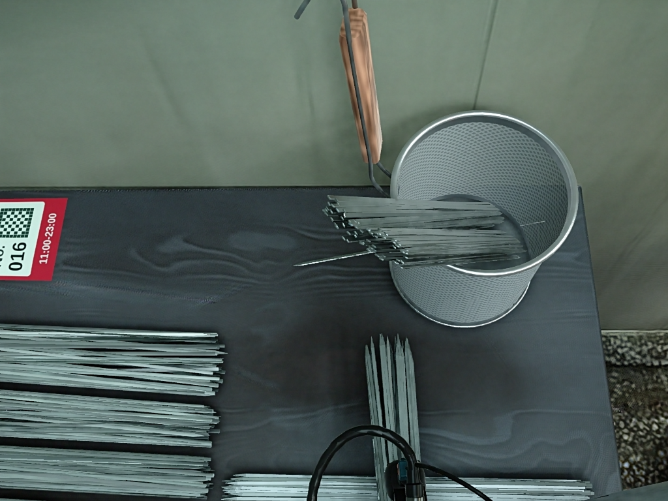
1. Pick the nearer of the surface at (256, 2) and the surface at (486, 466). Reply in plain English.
Going with the surface at (256, 2).
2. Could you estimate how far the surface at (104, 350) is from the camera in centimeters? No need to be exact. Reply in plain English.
The surface at (104, 350) sits about 72 cm away.
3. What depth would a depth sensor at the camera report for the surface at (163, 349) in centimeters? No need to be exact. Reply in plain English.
The depth is 70 cm.
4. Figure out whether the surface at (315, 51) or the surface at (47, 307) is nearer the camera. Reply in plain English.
The surface at (315, 51) is the nearer one.
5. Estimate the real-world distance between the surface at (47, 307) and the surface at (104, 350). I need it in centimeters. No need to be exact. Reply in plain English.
The distance is about 8 cm.
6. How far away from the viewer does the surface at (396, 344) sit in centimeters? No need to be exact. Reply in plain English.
It's about 67 cm away.
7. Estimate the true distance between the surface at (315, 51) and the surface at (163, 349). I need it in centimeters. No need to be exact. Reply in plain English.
About 33 cm apart.
